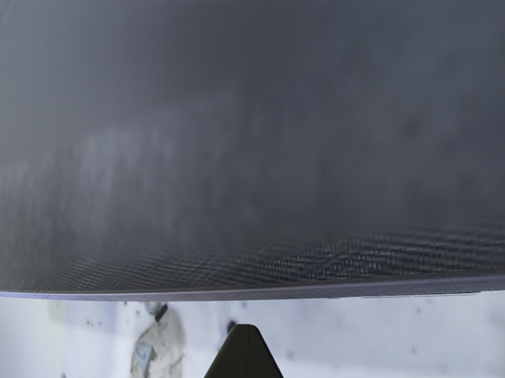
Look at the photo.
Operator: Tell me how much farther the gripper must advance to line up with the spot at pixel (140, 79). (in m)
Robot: 0.038 meters
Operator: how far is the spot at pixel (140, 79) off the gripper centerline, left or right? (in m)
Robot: Left by 0.024 meters
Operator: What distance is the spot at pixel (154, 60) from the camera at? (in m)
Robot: 0.125 meters
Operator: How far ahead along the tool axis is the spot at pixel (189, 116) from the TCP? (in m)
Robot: 0.021 meters
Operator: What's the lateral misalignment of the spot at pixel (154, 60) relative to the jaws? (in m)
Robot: Left by 0.020 meters
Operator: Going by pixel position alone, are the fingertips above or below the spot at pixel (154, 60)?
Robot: Below
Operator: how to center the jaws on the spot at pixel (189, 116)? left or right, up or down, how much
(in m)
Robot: Left by 0.012 meters; up by 0.041 meters
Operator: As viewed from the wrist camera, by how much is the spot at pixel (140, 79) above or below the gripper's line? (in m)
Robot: Up by 0.043 meters
